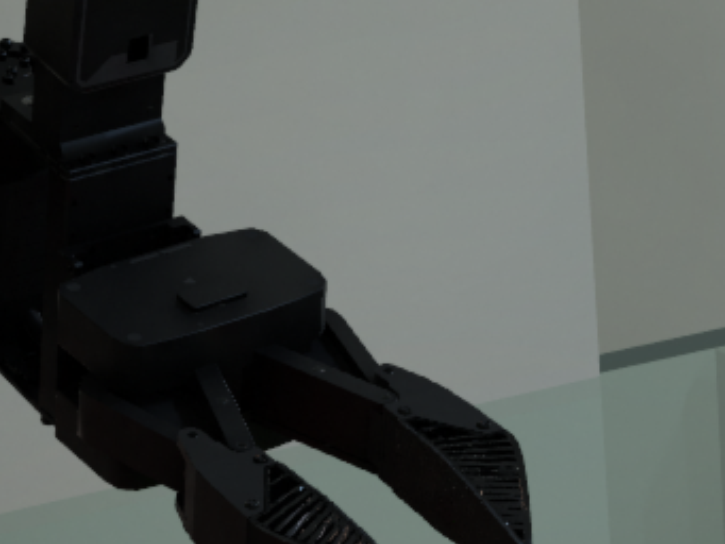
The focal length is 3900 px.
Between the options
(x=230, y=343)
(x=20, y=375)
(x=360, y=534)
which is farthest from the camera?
(x=20, y=375)

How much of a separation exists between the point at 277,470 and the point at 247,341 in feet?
0.21

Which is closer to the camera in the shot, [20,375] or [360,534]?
[360,534]

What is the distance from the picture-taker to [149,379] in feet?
3.93

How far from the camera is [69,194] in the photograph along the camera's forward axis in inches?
48.48

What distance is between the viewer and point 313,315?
4.034ft

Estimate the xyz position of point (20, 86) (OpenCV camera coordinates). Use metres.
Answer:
(-0.112, -0.061, 1.274)

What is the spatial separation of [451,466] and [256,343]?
3.37 inches

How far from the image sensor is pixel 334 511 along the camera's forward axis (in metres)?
1.15

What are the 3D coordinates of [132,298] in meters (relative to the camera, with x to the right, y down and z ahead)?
(-0.072, 0.008, 1.215)

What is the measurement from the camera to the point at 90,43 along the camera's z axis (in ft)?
3.95

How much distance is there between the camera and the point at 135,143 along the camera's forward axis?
1246 mm

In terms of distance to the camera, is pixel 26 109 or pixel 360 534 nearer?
pixel 360 534

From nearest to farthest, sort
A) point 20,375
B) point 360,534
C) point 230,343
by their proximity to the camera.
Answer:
point 360,534 → point 230,343 → point 20,375

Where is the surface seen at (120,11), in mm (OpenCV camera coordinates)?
(-75, -80, 1204)

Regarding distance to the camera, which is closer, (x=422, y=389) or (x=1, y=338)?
(x=422, y=389)

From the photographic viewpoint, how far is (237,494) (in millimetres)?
1148

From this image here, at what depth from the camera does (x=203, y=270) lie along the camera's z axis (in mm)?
1232

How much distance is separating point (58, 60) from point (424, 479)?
173 millimetres

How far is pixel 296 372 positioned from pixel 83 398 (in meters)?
0.07

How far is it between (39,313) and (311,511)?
0.674 ft

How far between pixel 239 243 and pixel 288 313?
0.04 metres

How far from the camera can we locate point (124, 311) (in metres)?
1.21
